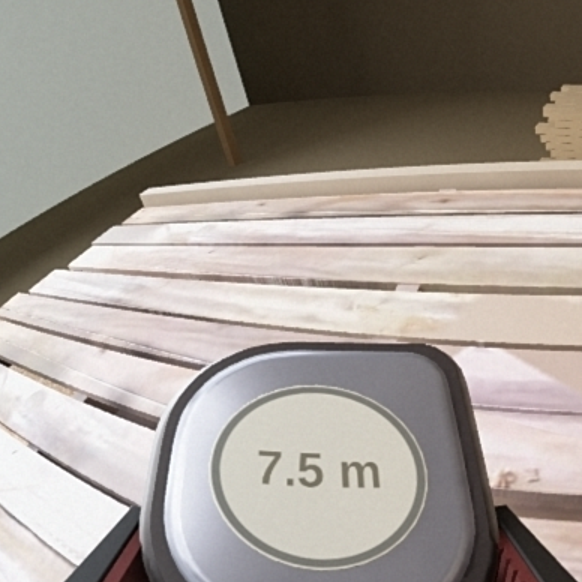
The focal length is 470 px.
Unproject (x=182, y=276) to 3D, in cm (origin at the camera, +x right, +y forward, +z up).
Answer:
(-16.4, 70.1, 2.0)

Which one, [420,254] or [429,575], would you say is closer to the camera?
[429,575]

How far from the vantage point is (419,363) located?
107 millimetres

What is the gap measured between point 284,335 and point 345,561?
420mm

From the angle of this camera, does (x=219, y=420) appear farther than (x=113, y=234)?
No

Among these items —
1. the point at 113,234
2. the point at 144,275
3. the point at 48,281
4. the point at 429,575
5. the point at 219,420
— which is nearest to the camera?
the point at 429,575

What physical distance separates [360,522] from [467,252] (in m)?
0.498

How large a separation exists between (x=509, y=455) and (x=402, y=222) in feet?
1.275

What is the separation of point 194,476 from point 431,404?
0.172ft

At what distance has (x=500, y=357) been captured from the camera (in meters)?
0.379

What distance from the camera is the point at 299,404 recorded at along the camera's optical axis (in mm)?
100

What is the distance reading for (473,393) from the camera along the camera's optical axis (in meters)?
0.359

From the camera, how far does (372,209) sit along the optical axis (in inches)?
27.06

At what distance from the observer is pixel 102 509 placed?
358 millimetres

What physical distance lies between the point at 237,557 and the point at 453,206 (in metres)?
0.620

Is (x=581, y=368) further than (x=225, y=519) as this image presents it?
Yes

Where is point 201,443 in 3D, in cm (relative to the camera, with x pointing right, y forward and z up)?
(-1.9, 9.5, -3.2)

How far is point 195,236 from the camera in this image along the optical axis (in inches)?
31.07

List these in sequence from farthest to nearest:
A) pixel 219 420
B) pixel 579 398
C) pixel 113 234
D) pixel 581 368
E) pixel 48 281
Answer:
pixel 113 234 > pixel 48 281 > pixel 581 368 > pixel 579 398 > pixel 219 420

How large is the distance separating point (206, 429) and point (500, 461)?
0.282m

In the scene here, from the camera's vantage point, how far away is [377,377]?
10.5cm

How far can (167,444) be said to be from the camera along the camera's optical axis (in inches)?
3.85

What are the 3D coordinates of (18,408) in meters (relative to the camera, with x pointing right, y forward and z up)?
(-0.334, 0.506, -0.151)
